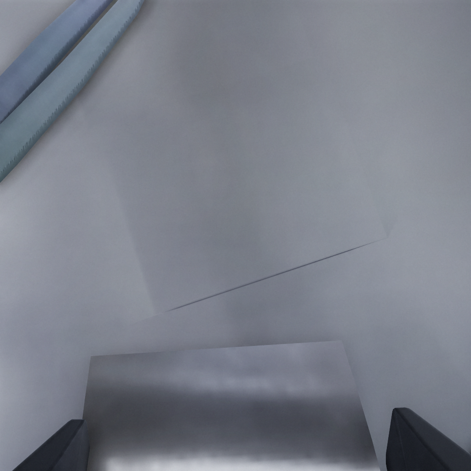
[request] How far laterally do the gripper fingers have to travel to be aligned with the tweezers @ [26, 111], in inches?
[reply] left 2.4
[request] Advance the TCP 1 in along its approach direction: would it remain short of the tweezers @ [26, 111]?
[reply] Yes
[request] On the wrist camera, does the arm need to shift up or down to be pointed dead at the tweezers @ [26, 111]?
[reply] up
